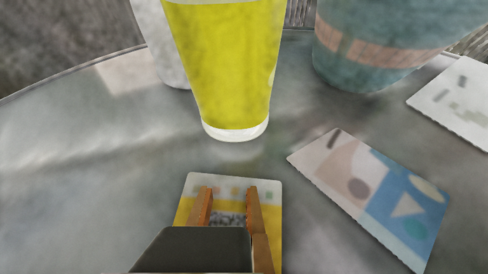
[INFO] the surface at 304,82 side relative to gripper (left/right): right
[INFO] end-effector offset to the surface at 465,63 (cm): 28.9 right / 7.1 up / 14.7 forward
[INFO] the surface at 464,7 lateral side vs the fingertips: right
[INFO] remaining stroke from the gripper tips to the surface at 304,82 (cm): 12.5
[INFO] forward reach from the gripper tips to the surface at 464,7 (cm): 3.6
